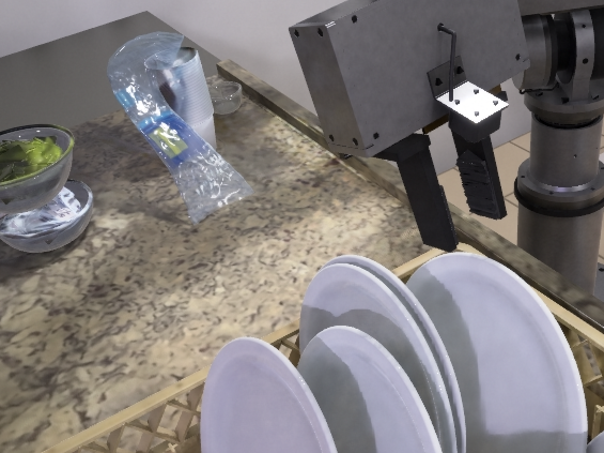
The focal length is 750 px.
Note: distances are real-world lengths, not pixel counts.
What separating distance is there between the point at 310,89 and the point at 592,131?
74.4cm

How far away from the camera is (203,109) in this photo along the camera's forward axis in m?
1.104

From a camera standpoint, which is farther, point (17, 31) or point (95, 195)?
point (17, 31)

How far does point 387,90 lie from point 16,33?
4.704ft

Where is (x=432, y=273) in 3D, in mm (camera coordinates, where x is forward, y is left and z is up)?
(590, -102, -37)

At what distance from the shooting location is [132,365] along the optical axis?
0.804 meters

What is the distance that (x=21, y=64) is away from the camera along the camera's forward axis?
159.9 cm

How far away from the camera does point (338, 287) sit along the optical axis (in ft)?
1.903

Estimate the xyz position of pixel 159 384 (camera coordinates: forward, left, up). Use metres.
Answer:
(0.775, 0.147, -0.164)

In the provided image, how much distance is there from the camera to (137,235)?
1.006 metres

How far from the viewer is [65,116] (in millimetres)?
1354

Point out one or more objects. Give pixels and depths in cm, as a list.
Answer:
- beige dish rack [174,452]: 58.2 cm

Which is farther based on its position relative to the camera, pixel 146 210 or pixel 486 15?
pixel 146 210

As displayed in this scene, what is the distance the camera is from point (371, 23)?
1.418ft

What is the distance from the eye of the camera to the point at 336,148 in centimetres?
47.6

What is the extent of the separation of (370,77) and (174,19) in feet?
4.898

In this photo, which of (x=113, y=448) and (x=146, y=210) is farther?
(x=146, y=210)

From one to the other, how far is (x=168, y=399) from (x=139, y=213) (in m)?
0.477
